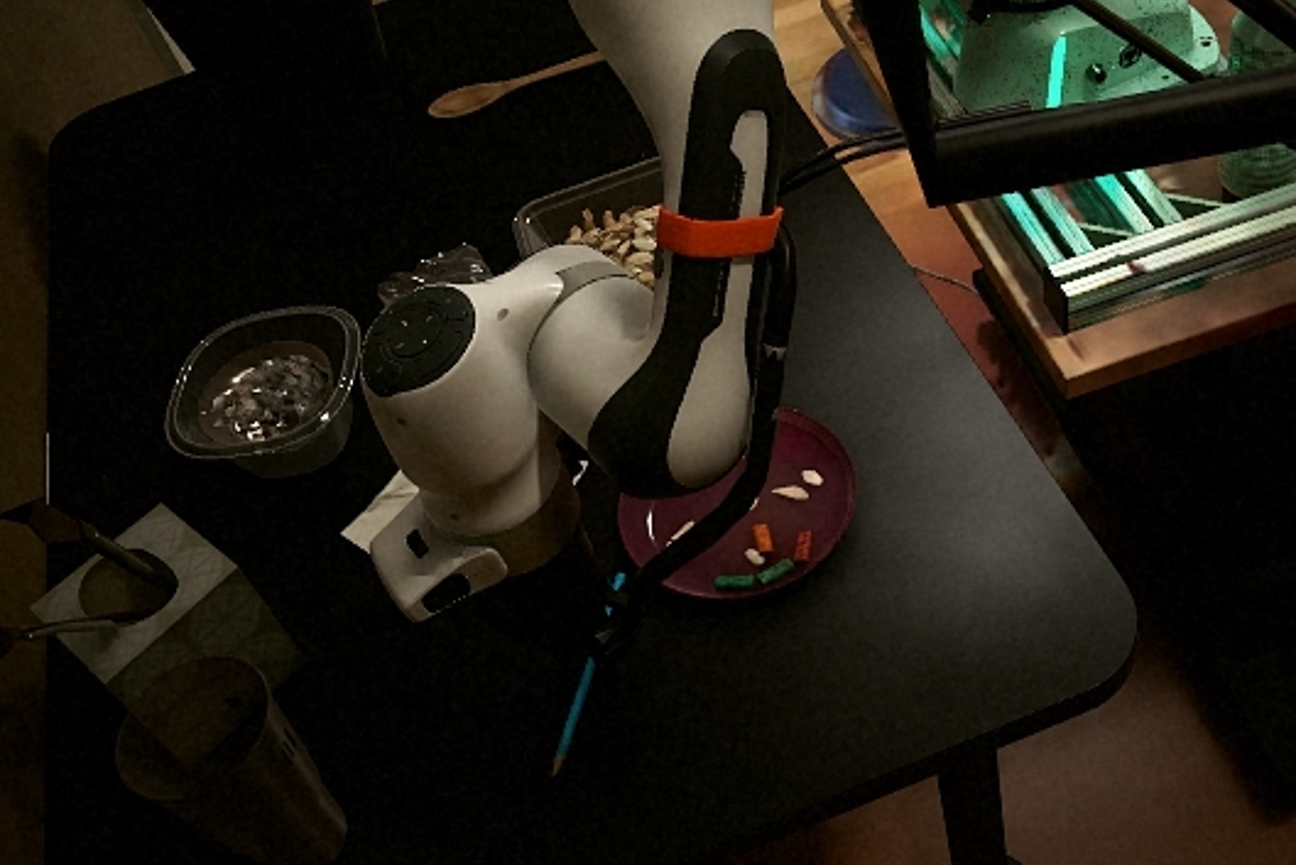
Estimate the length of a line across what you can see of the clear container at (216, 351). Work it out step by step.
Physical size ~ 14.9 cm
Opposite edges: (252, 472), (270, 311)
Size in pixels = sqrt((270 - 252)**2 + (472 - 311)**2) = 162 px
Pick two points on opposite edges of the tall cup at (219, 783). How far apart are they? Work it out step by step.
Physical size ~ 8.8 cm
Opposite edges: (172, 812), (298, 738)
Size in pixels = sqrt((298 - 172)**2 + (812 - 738)**2) = 146 px
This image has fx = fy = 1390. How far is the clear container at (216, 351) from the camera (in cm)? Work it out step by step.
Depth = focal length * physical size / size in pixels = 1390 * 14.9 / 162 = 127.8 cm
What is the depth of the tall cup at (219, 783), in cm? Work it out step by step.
Depth = focal length * physical size / size in pixels = 1390 * 8.8 / 146 = 83.8 cm
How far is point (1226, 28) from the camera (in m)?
1.277
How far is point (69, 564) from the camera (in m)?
1.203
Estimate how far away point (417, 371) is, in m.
0.730
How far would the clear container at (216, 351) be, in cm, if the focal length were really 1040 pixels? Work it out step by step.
Depth = focal length * physical size / size in pixels = 1040 * 14.9 / 162 = 95.7 cm
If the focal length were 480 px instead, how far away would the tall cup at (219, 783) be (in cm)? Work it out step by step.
Depth = focal length * physical size / size in pixels = 480 * 8.8 / 146 = 28.9 cm
